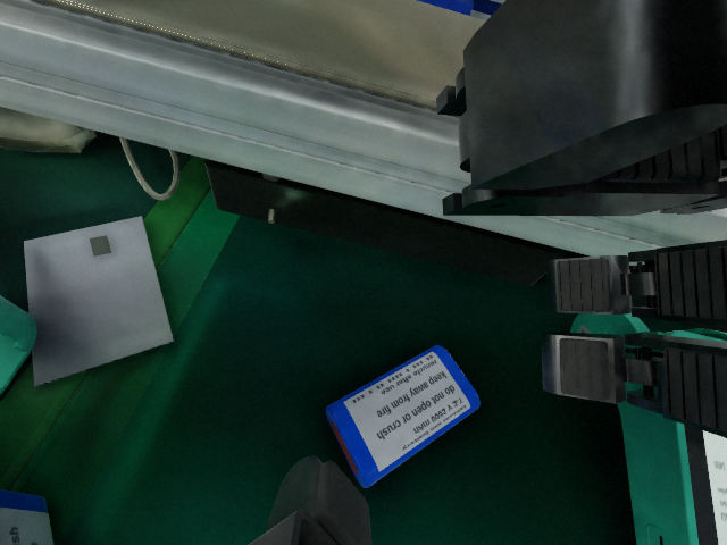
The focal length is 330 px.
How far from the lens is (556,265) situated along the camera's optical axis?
14.1cm

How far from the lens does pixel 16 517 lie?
103 millimetres

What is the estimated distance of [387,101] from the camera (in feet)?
0.539

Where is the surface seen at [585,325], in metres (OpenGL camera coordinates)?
(0.130, -0.031, -0.194)

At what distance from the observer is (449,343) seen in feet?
0.627

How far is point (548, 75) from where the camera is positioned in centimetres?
3.9

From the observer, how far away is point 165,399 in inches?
5.86

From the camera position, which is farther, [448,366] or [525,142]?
[448,366]

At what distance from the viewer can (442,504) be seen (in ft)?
0.478

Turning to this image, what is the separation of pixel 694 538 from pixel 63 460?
241 mm

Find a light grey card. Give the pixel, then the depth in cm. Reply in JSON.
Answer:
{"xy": [75, 307], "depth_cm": 16.2}

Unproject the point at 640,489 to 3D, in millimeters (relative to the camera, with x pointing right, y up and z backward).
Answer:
(119, -94, -142)

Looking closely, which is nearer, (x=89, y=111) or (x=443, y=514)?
(x=443, y=514)

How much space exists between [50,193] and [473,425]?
10.83 inches

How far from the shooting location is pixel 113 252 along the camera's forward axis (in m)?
0.181

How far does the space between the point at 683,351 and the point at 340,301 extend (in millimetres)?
145

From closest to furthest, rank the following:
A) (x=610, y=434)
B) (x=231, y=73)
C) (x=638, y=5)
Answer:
(x=638, y=5)
(x=231, y=73)
(x=610, y=434)

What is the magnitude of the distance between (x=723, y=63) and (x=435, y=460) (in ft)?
0.542
